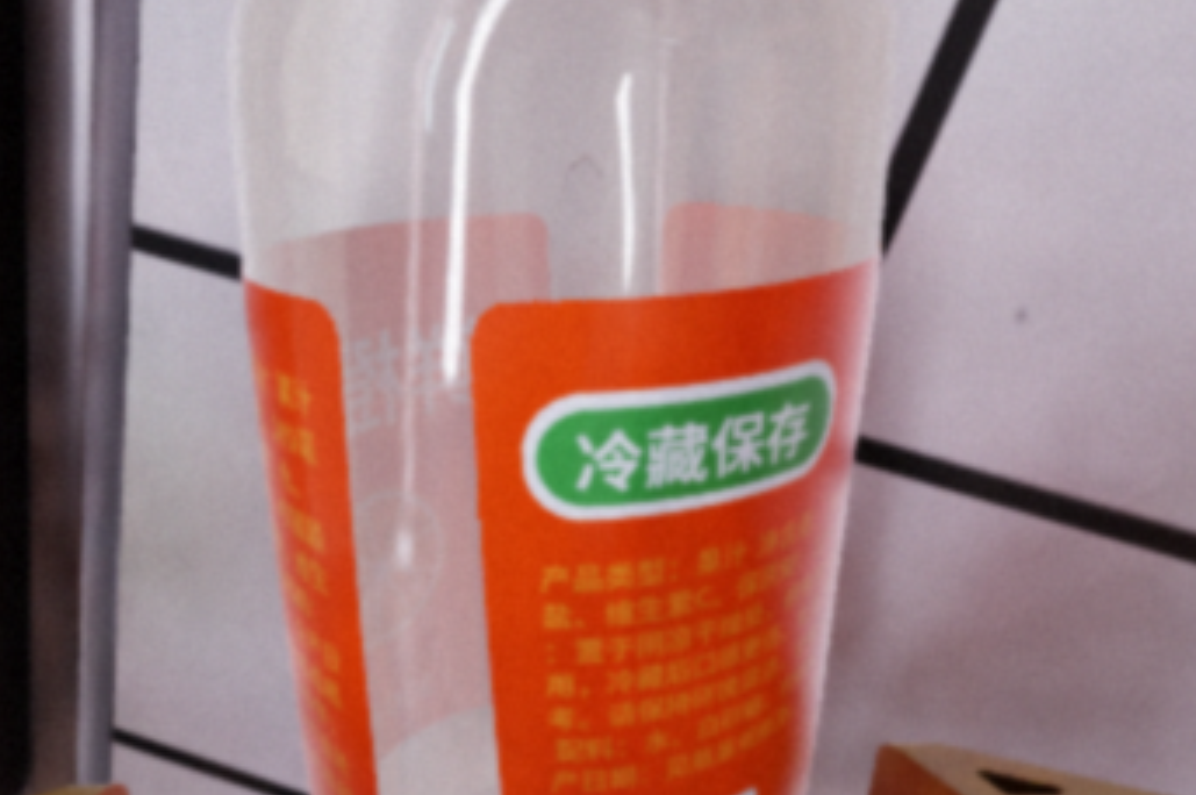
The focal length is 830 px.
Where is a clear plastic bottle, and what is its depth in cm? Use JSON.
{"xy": [577, 636], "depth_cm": 6.2}
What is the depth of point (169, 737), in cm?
16.0
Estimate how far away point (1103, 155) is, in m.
0.09
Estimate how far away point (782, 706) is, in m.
0.07
